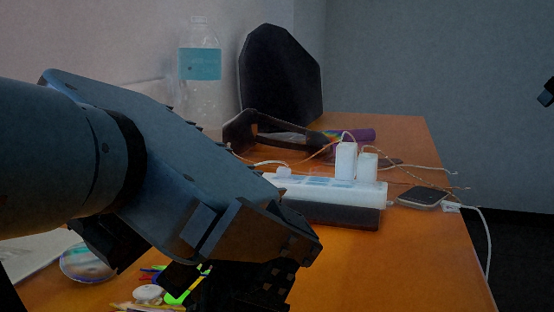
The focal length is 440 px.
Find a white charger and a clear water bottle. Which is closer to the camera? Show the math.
White charger: pixel (363, 176), depth ≈ 68.3 cm
Clear water bottle: pixel (196, 72), depth ≈ 90.1 cm
Depths: 68.3 < 90.1
Answer: white charger
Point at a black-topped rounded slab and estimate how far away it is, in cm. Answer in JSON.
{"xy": [417, 194], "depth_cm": 70.8}
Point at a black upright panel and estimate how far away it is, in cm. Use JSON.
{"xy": [294, 82], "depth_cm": 144.4}
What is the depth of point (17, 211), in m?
0.11
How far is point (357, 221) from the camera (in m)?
0.59
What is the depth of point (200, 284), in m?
0.30
